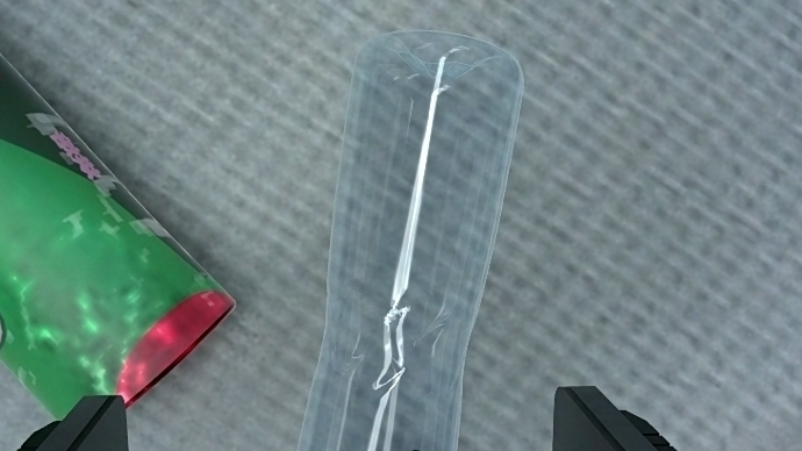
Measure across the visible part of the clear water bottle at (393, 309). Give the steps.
Physical size: about 5.0 cm
Edge pixels: (326, 299), (474, 321)
Apparent size = sqrt((474 - 326)^2 + (321 - 299)^2) = 150 px
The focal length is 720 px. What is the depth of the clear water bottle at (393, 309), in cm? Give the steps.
Distance from the camera = focal length * physical size / apparent size = 720 * 5.0 / 150 = 24.0 cm
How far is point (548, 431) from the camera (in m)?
0.286
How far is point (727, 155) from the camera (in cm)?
28.6
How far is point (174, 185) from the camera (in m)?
0.277
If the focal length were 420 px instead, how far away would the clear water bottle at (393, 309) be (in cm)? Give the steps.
Distance from the camera = focal length * physical size / apparent size = 420 * 5.0 / 150 = 14.0 cm
